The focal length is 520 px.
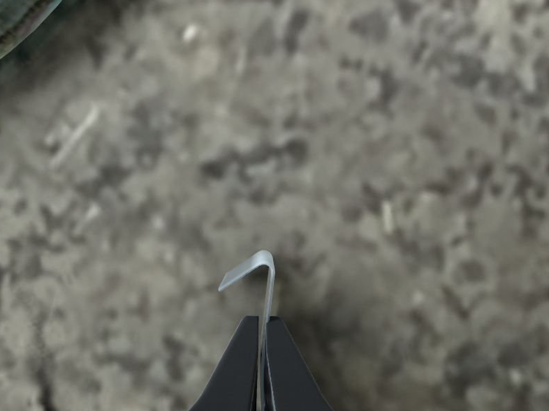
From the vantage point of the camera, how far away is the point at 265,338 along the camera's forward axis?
0.10 m

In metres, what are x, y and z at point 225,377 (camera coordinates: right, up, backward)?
(-0.008, -0.027, -0.081)

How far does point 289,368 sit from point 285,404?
0.036 feet

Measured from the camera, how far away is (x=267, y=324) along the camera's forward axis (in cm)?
10.2

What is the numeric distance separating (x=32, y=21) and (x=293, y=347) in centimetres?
9.5

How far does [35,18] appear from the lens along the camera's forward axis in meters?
0.12

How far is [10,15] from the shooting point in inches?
4.48

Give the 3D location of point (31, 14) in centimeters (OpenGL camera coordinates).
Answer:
(-5.6, 4.4, -11.8)

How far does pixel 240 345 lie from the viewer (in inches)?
3.63

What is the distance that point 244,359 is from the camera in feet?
0.28

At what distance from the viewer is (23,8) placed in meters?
0.12

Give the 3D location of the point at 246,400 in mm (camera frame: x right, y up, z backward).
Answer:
(-4, -28, -74)

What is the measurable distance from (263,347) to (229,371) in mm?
22

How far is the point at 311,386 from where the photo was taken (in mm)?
79

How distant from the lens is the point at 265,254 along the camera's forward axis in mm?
117
